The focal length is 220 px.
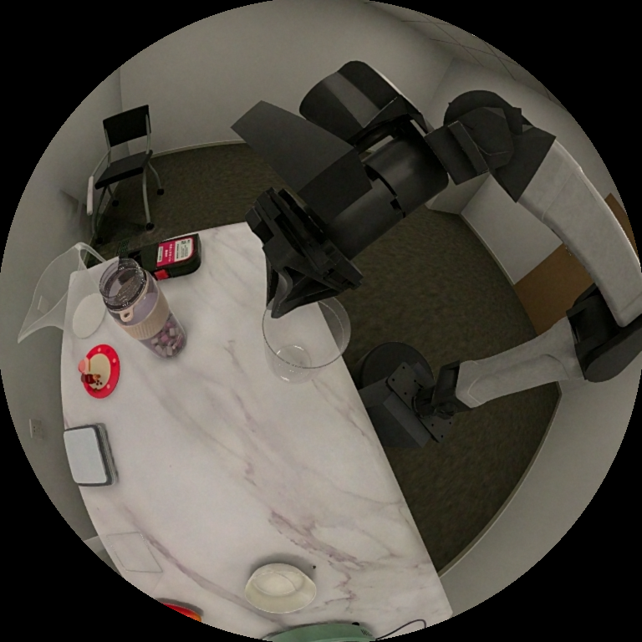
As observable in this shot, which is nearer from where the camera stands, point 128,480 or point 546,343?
point 546,343

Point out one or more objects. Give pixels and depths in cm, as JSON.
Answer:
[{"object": "white small bowl", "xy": [277, 568], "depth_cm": 19.4}, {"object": "red patterned coaster", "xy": [98, 381], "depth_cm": 27.0}, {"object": "smoky clear bottle", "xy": [150, 322], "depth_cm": 23.4}, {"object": "clear plastic measuring jug", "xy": [73, 301], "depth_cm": 22.4}]

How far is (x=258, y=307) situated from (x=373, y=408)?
0.32 meters

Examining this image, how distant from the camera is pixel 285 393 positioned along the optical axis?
37.6cm

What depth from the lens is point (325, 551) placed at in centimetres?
24.7

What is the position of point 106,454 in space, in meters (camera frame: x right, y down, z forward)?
(-0.378, 0.235, 0.210)

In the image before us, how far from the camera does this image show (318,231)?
13.1cm

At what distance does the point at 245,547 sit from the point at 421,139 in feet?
1.84

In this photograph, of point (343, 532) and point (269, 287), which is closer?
point (269, 287)

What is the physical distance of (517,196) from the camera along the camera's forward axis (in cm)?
8.3

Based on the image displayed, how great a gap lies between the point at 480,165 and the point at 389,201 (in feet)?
0.22

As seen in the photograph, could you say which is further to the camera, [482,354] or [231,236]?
[482,354]

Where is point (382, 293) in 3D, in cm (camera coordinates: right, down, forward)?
(43.0, -19.0, 151.7)

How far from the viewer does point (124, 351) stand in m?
0.32

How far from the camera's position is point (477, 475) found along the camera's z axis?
1.04 meters

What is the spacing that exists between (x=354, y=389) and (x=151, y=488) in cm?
43.7

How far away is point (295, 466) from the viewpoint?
32.0 centimetres

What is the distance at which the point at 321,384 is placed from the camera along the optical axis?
1.311 ft
